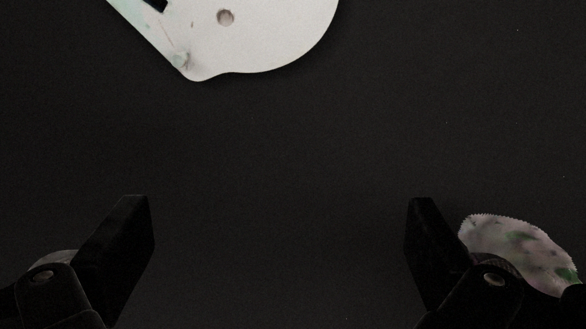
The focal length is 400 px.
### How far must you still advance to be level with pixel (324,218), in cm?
~23.2 centimetres

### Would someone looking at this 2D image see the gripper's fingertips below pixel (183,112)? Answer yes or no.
yes

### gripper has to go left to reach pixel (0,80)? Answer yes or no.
yes

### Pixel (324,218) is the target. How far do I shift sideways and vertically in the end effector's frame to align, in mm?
38 millimetres to the right / 151 millimetres down

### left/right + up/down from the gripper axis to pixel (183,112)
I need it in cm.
9.6 centimetres to the left / 3.6 centimetres down

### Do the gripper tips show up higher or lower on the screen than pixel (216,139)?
lower

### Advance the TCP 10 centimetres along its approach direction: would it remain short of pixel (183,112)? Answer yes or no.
yes

